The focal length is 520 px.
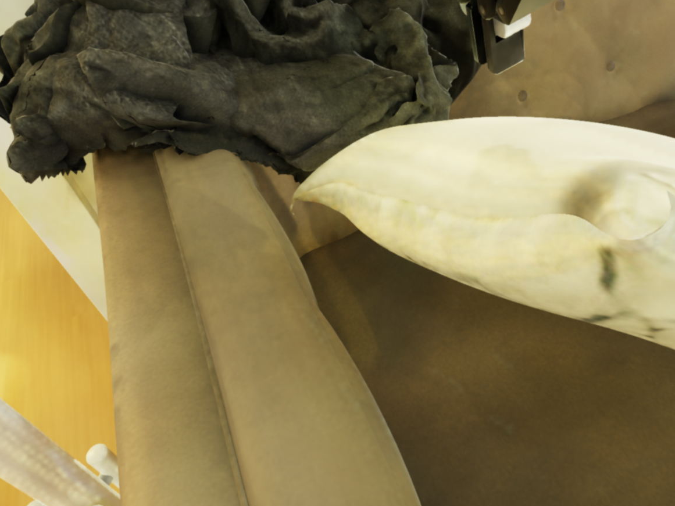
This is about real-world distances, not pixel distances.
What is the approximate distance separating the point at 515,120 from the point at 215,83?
266 mm

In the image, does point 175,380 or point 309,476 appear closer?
point 309,476

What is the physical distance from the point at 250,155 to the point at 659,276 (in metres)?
0.378

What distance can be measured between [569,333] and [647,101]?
50.2cm

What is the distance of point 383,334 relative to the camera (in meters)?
0.638

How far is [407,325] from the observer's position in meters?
0.636

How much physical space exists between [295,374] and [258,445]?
1.78 inches

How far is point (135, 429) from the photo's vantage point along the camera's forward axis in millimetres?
329

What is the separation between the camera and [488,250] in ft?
0.925

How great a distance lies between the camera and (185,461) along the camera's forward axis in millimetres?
310

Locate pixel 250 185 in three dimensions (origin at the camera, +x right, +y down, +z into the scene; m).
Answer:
(-0.077, -0.060, 0.463)

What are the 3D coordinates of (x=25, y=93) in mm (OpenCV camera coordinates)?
(-277, -142, 467)

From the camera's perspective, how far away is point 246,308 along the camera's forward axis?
355mm

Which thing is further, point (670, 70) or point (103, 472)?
point (670, 70)

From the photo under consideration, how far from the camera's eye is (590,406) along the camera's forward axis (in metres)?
0.514

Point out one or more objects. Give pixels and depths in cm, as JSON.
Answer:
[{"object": "cream pillow", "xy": [451, 200], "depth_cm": 30.8}]

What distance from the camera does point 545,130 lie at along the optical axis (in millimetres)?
349
